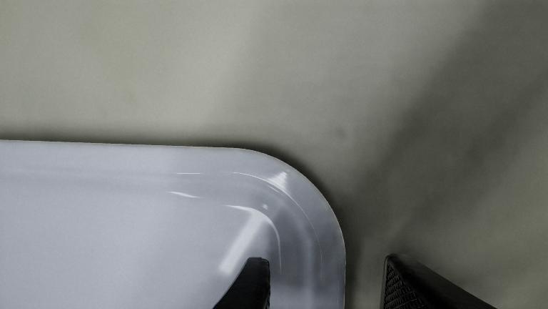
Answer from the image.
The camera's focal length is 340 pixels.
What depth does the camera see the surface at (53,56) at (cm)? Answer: roughly 11.4 cm
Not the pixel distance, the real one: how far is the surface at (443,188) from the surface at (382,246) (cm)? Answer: roughly 2.4 cm
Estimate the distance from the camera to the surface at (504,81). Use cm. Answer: roughly 8.6 cm
